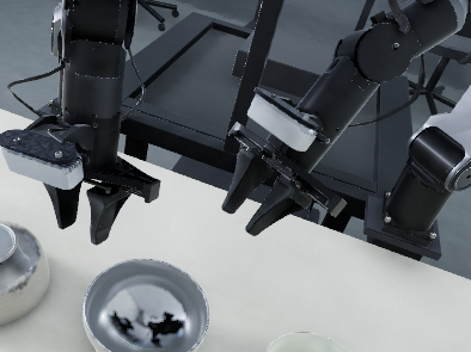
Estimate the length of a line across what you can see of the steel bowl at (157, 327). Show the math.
True span ≈ 13.6 cm
Edge pixels: (82, 317), (209, 317)
Span in pixels = 209 - 82 = 127 px
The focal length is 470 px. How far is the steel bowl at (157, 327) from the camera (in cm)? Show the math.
Depth = focal length * true span / span in pixels = 470 * 13.6 / 127 = 50.3 cm
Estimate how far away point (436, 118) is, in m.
0.673
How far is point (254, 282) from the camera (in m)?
0.650
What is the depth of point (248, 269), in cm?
66.7
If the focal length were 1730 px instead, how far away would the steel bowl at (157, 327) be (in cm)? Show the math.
Depth = focal length * true span / span in pixels = 1730 * 13.6 / 127 = 185.3 cm
